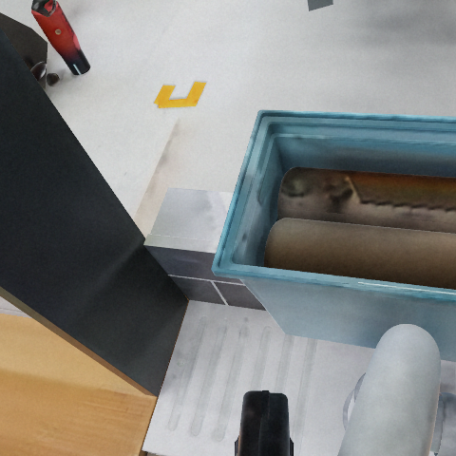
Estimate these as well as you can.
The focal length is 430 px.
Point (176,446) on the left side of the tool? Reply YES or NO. YES
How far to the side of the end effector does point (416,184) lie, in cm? right 7.4 cm
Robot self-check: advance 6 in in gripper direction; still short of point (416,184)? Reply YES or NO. NO
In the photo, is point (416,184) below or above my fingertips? above
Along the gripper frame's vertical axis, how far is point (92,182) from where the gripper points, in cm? up 6.7 cm
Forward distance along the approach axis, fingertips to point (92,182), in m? 0.114 m
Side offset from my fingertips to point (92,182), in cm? left 9.6 cm
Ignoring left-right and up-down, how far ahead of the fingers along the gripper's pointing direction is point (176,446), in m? 0.167 m
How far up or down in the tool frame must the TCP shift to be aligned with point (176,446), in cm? down 12.4 cm
